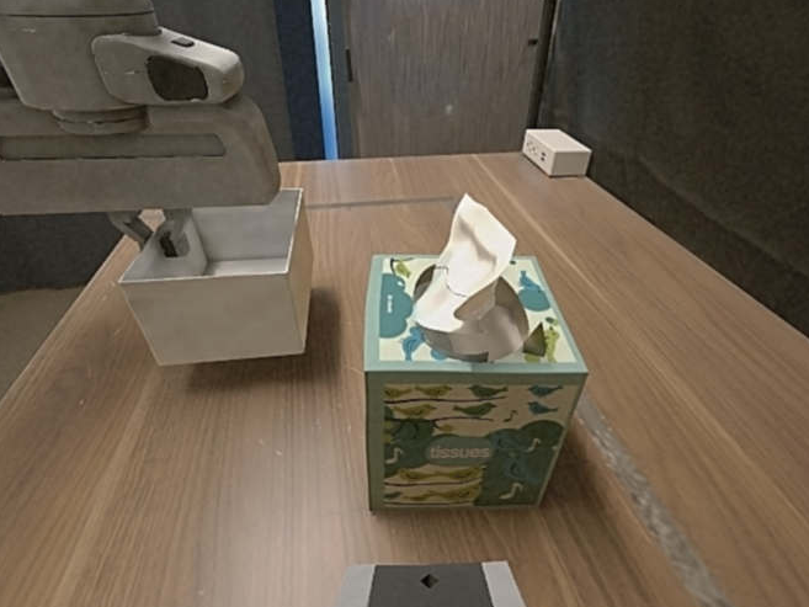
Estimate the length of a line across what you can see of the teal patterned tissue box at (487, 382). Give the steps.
Physical span ≈ 10.8 cm
Edges: (364, 382), (584, 382)
Span in the image = 584 - 364 = 220 px
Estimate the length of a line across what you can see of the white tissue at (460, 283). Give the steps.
Physical span ≈ 8.2 cm
Edges: (443, 355), (480, 204)
Span in the image = sqrt((480 - 443)^2 + (355 - 204)^2) = 155 px
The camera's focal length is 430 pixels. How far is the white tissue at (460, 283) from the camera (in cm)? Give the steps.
Distance from the camera = focal length * physical span / span in the image = 430 * 8.2 / 155 = 22.7 cm
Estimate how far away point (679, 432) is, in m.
0.338
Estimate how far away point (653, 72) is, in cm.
59.2
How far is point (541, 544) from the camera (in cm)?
26.8
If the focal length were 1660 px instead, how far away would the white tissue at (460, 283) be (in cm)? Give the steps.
Distance from the camera = focal length * physical span / span in the image = 1660 * 8.2 / 155 = 87.8 cm
